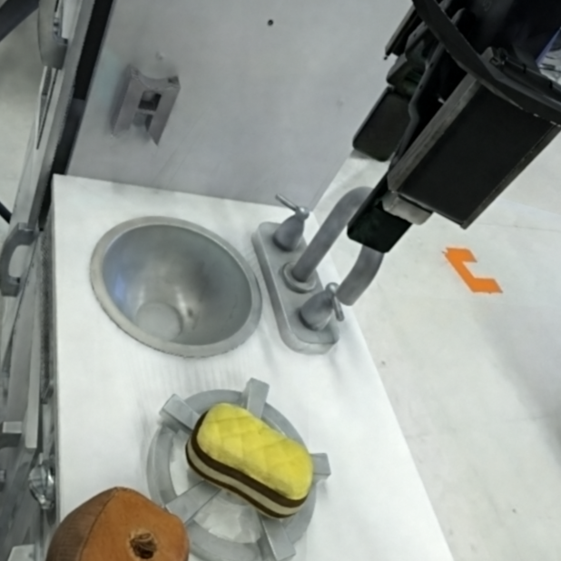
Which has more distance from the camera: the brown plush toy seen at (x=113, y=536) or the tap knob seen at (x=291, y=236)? Farther: the tap knob
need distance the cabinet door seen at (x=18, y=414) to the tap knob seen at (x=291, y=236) Somewhere around 31.4 cm.
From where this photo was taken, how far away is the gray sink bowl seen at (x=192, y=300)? 64.0 cm, roughly.
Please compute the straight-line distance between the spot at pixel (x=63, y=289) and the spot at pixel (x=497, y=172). Around 40.2 cm.
